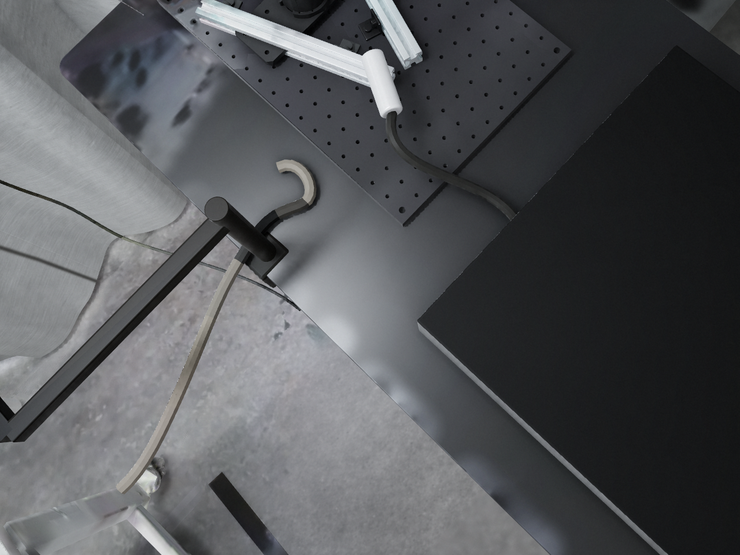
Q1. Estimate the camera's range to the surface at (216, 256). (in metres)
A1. The surface at (216, 256) sits about 1.97 m away.

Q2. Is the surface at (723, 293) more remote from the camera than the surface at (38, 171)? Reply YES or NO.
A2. NO

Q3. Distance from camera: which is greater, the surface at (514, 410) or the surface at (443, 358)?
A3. The surface at (443, 358) lies farther out.

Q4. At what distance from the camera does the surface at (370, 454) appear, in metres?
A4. 1.83 m, roughly.

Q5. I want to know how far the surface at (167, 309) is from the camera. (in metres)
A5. The surface at (167, 309) sits about 1.96 m away.

